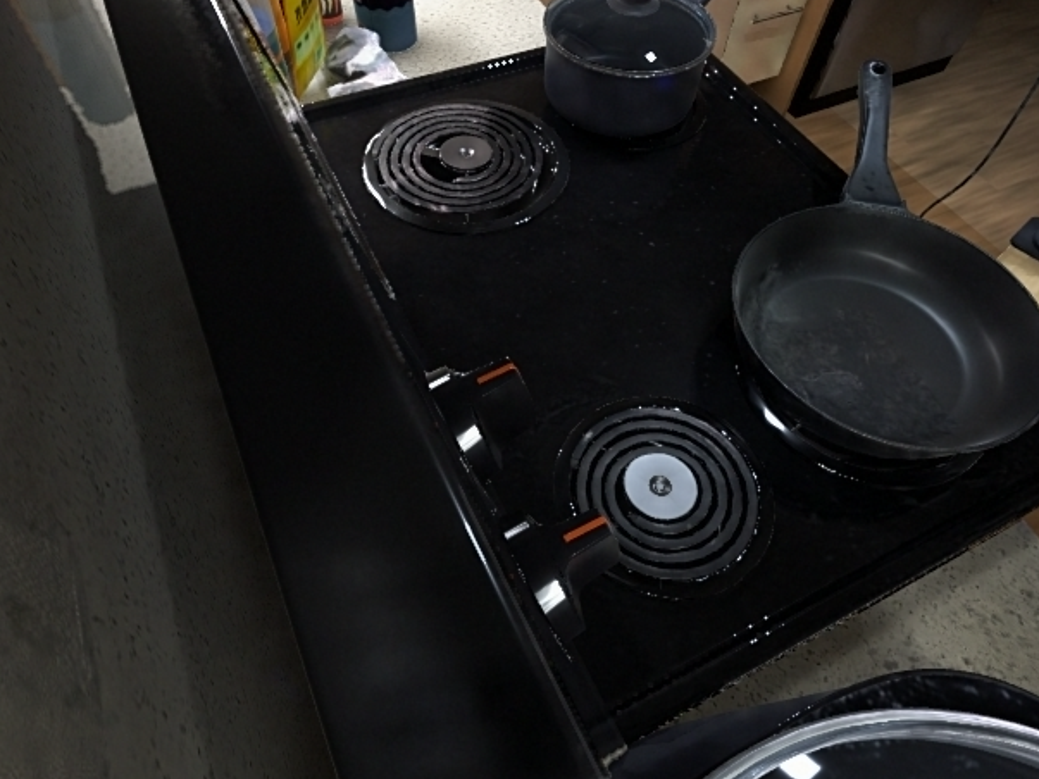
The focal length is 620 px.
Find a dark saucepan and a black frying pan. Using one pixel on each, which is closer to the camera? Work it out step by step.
Dark saucepan: pixel (645, 102), depth ≈ 67.9 cm
Black frying pan: pixel (898, 357), depth ≈ 56.7 cm
Depths: 56.7 < 67.9
Answer: black frying pan
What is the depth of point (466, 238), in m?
0.65
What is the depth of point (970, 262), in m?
0.57
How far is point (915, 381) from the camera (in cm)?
55.4
